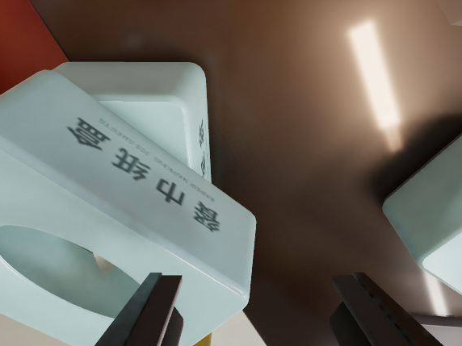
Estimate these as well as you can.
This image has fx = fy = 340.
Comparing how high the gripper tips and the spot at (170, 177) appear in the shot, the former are lower.
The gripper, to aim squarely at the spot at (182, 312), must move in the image down.
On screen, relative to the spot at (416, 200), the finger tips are lower.
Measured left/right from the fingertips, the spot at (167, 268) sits 4 centimeters left.
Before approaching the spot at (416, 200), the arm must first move 14 centimeters right and 1 centimeter up.
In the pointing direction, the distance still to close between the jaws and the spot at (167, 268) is 3 centimeters.
